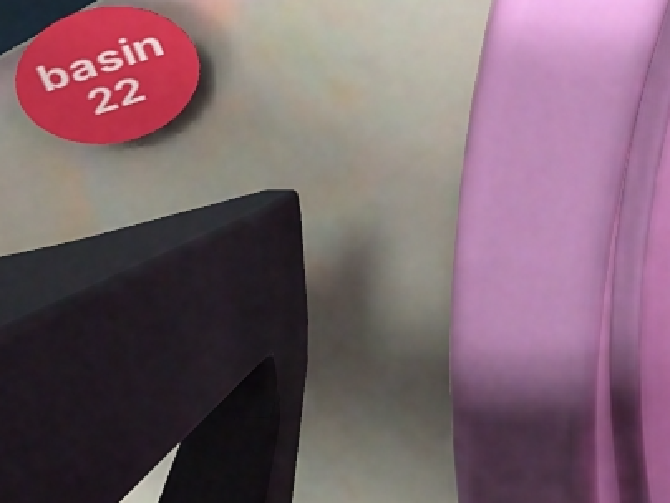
What's the depth of the spot at x=420, y=180 in this frame? A rough figure will do.
I'd say 0.18 meters.
The small red sticker label located at x=98, y=58 is how far from the camera? A rough figure will do.
Around 0.16 meters.
What distance is the spot at x=335, y=301 from the camera at? A rough figure will do.
Roughly 0.18 meters.
